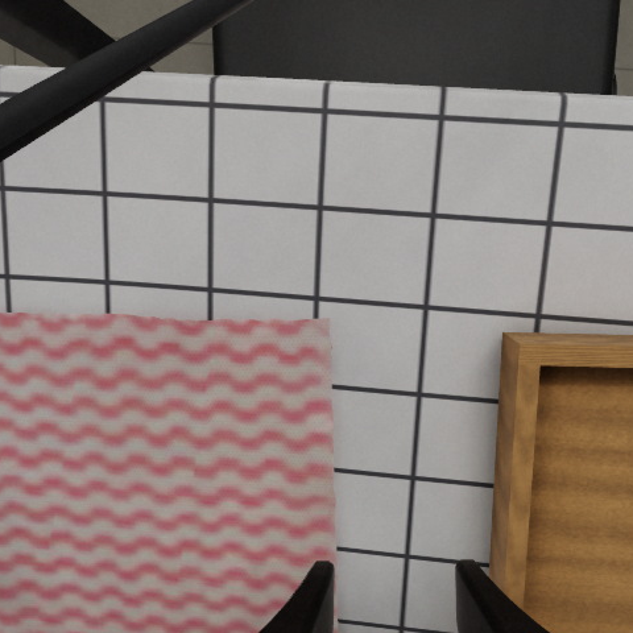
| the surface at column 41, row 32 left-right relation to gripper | left |
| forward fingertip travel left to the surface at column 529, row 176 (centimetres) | 3.6 |
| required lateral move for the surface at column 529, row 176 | right |
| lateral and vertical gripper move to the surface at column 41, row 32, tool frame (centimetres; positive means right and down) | (-26.2, -30.7) |
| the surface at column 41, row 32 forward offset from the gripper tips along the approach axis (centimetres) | 17.6 |
